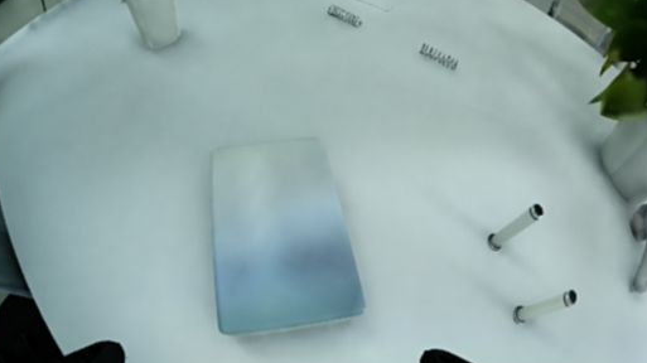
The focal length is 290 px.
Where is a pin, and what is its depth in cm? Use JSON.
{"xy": [554, 303], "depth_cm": 12.4}
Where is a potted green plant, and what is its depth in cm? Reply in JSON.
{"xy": [619, 159], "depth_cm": 20.8}
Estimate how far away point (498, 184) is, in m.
0.226
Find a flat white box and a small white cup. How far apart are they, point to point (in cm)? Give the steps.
Flat white box: at (299, 279), depth ~ 15.2 cm
Small white cup: at (162, 22), depth ~ 30.5 cm
Difference across the image ~ 29.3 cm
Depth difference = 30.5 - 15.2 = 15.3 cm
Total distance = sqrt(difference across the image**2 + depth difference**2) = sqrt(29.3**2 + 15.3**2) = 33.1 cm
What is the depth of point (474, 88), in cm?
30.1
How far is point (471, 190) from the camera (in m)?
0.222
